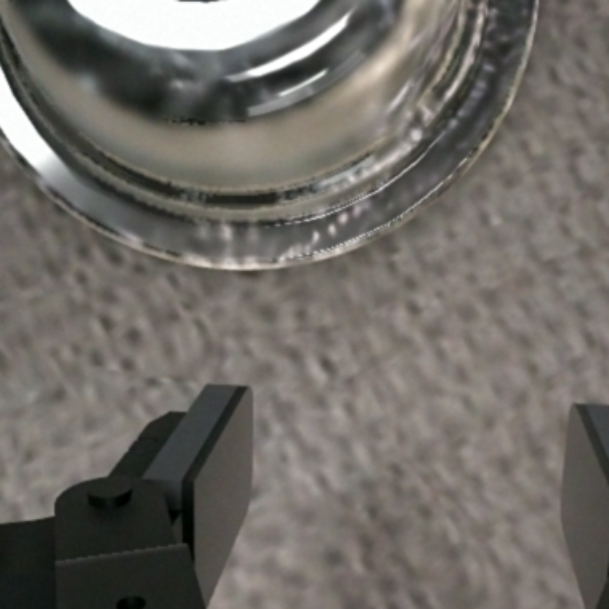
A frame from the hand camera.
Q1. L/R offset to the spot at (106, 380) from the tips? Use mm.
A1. 69 mm to the left

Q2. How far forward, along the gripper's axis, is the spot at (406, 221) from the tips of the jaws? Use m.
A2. 0.071 m

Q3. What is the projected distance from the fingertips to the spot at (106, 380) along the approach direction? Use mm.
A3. 61 mm

